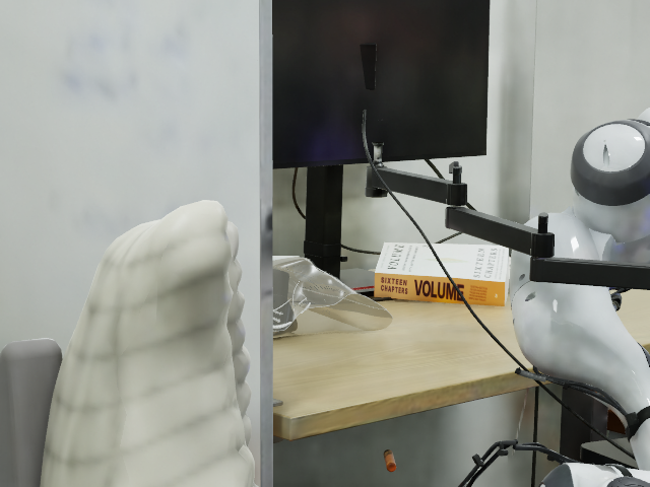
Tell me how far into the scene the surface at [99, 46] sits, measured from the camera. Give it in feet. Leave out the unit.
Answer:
6.7
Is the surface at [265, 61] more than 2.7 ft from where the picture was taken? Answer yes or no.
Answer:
yes
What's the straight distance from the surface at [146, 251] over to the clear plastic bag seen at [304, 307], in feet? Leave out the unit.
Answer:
3.6
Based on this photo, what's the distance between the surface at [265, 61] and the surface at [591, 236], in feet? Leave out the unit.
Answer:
1.4
